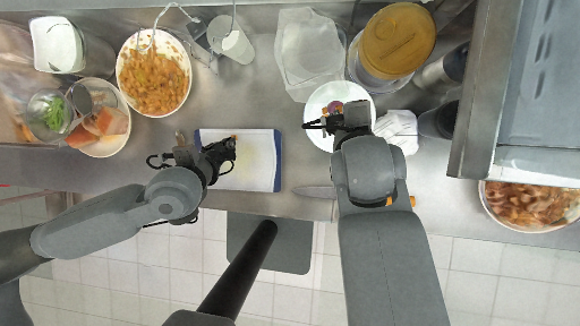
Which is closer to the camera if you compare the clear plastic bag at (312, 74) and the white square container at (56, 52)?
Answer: clear plastic bag
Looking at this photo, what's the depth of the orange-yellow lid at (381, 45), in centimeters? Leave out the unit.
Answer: 44.9
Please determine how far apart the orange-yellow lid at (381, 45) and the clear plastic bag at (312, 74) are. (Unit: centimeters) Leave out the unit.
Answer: 17.0
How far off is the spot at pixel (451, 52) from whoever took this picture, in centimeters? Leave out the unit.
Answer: 46.3
